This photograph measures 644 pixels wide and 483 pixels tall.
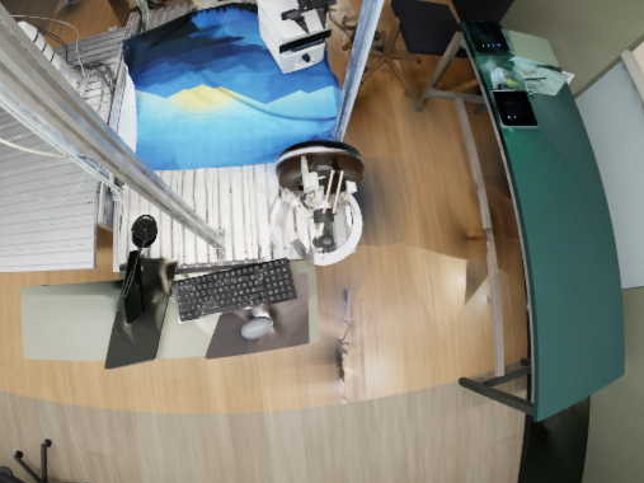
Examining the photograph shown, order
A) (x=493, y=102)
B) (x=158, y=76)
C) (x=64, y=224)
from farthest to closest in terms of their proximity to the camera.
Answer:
(x=493, y=102) > (x=158, y=76) > (x=64, y=224)

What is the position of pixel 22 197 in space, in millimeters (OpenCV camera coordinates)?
(-1107, -147, 896)

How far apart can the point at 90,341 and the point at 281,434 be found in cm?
111.0

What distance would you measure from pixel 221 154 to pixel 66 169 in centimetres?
58.2

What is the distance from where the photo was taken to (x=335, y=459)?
1.59m

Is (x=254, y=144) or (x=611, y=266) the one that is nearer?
(x=254, y=144)

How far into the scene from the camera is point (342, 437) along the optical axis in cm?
162.1

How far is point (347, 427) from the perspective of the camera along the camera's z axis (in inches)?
64.35

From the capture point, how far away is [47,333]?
0.90 meters

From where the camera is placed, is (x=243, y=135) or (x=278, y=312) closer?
(x=278, y=312)

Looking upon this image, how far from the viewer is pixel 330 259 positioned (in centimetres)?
104.1

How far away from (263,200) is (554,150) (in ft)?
4.18

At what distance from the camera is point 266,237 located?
1040mm

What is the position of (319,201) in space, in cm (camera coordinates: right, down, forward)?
(-0.7, -10.8, 91.1)

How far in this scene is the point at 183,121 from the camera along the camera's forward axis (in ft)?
3.56

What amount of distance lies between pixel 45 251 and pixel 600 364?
2233 mm

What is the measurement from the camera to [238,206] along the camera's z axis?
104.9cm

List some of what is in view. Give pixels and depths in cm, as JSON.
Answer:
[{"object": "laptop", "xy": [141, 332], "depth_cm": 93.0}, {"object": "keyboard", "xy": [196, 304], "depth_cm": 98.1}, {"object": "mouse", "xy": [259, 326], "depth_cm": 96.6}]
